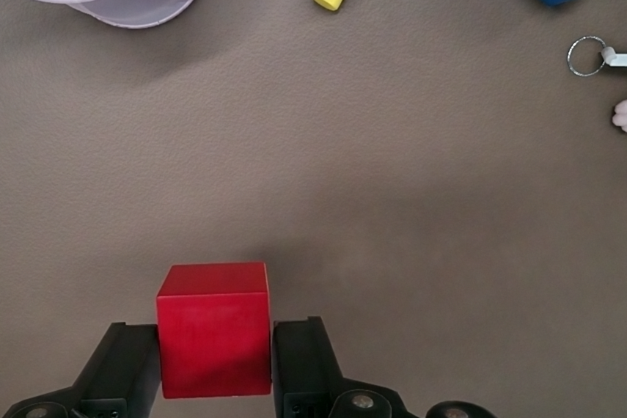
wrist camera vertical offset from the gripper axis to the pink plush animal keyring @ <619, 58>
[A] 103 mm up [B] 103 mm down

A

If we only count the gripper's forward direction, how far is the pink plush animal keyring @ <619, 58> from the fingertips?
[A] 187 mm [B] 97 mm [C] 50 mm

B

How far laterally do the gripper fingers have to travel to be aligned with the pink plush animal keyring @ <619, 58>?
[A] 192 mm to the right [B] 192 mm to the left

A

